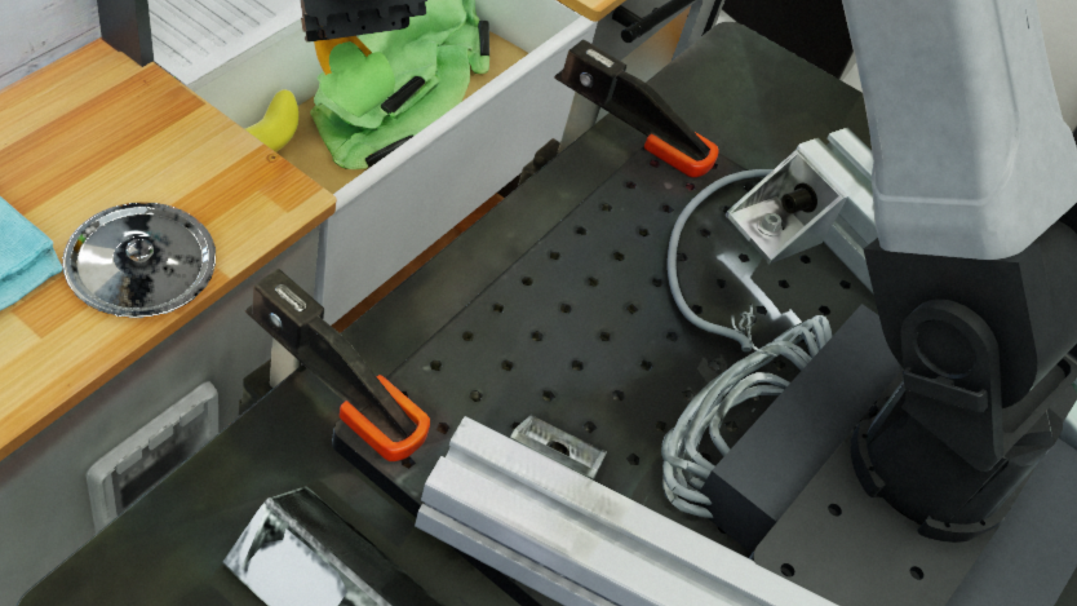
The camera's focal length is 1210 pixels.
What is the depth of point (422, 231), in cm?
101.7
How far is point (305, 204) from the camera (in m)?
0.853
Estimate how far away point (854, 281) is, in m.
0.668
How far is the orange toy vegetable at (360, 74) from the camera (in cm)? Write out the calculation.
Physical span ≈ 4.7 cm
Endpoints: (321, 81), (392, 70)
Apparent span = sqrt((392 - 321)^2 + (81 - 70)^2) = 72 px
Distance = focal length * physical span / apparent span = 1210 * 4.7 / 72 = 79.0 cm
